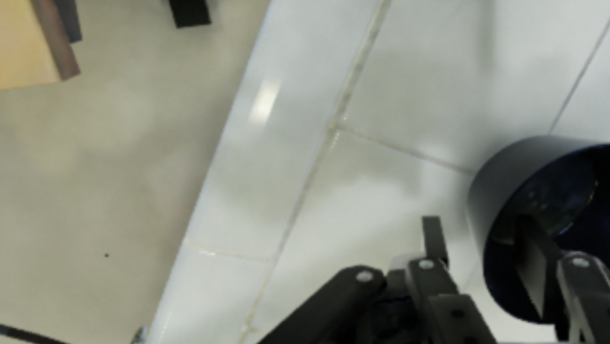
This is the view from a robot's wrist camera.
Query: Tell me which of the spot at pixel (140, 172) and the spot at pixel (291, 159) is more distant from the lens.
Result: the spot at pixel (140, 172)
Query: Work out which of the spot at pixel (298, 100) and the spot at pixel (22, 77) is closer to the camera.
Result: the spot at pixel (298, 100)
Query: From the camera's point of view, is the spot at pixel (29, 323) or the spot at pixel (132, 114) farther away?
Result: the spot at pixel (29, 323)
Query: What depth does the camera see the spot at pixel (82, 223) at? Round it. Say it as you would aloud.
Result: forty-eight inches
